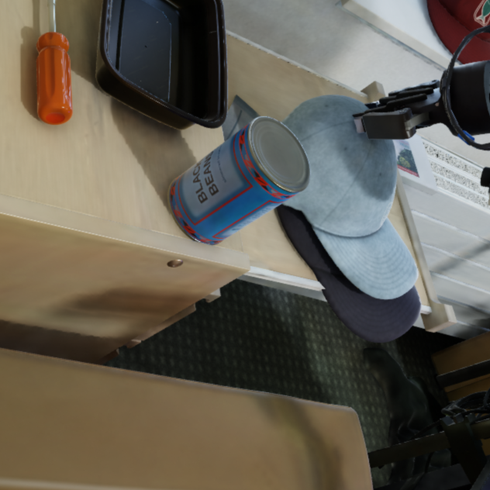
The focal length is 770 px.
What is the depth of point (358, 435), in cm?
78.9
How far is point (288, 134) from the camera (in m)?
0.69
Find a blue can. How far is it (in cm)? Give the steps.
Pixel: (260, 160)
Opposite edges: (179, 229), (298, 139)
Apparent size = sqrt((298 - 179)^2 + (229 - 139)^2) = 149 px
Actual size: about 13.5 cm
Distance from the camera = focal length * actual size / apparent size = 770 * 13.5 / 149 = 69.8 cm
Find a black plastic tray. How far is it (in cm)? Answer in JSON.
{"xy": [180, 57], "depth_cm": 83.9}
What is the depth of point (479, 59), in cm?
128.7
